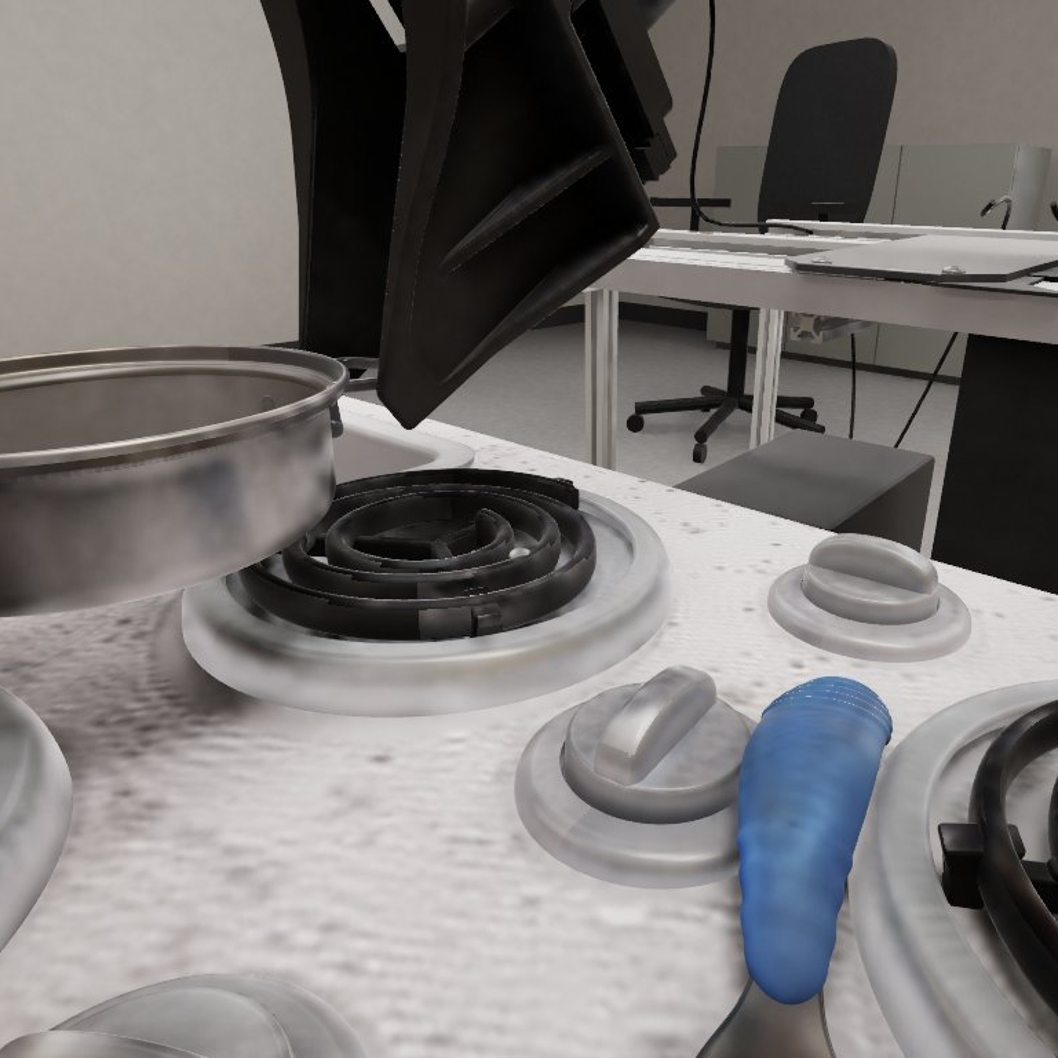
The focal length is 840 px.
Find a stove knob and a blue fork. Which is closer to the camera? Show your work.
Stove knob: pixel (904, 579), depth ≈ 21.8 cm
Blue fork: pixel (845, 723), depth ≈ 15.1 cm
Comparison: 15.1 < 21.8
Closer: blue fork
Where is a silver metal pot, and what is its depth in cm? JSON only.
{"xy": [11, 477], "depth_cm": 12.5}
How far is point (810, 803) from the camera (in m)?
0.133
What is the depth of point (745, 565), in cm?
25.8
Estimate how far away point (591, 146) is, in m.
0.195
